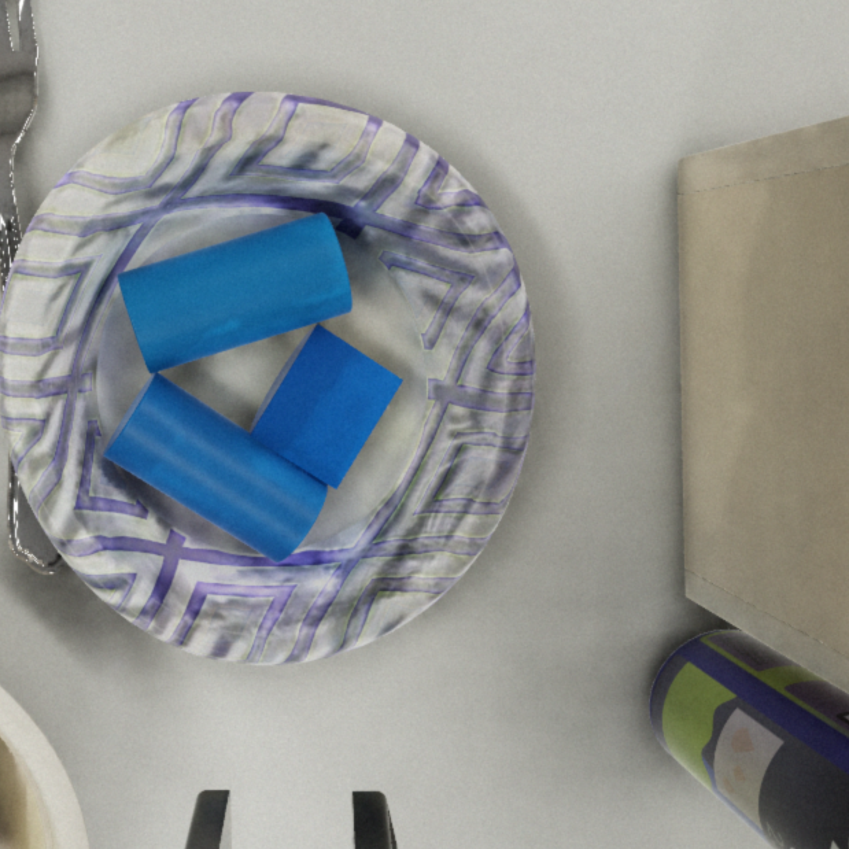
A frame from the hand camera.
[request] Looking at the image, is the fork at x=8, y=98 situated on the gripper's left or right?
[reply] left
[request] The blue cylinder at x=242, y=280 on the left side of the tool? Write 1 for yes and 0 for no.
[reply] 1
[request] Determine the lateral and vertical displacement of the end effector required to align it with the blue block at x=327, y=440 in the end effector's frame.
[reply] right 0.3 inches and up 2.4 inches
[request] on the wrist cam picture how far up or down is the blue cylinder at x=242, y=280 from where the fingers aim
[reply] up 4.2 inches
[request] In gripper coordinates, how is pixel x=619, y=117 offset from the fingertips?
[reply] right 3.7 inches, up 6.0 inches and forward 6.2 inches
